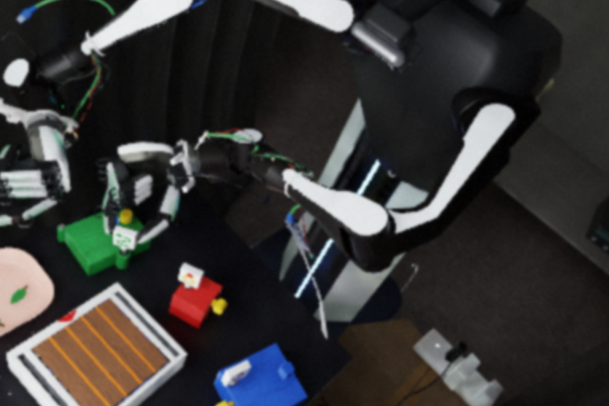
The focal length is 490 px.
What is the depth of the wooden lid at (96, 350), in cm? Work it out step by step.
True size ≈ 13.2 cm
Edges: (73, 322), (131, 393)
Apparent size = √((131 − 73)² + (393 − 322)²) = 92 px
Distance = focal length × true size / apparent size = 490 × 13.2 / 92 = 70.3 cm
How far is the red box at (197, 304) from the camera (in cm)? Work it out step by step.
True size ≈ 7.5 cm
Edges: (187, 321), (212, 280)
Apparent size = √((212 − 187)² + (321 − 280)²) = 48 px
Distance = focal length × true size / apparent size = 490 × 7.5 / 48 = 76.6 cm
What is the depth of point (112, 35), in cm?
82.1
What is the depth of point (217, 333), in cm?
80.7
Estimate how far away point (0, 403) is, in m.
0.640
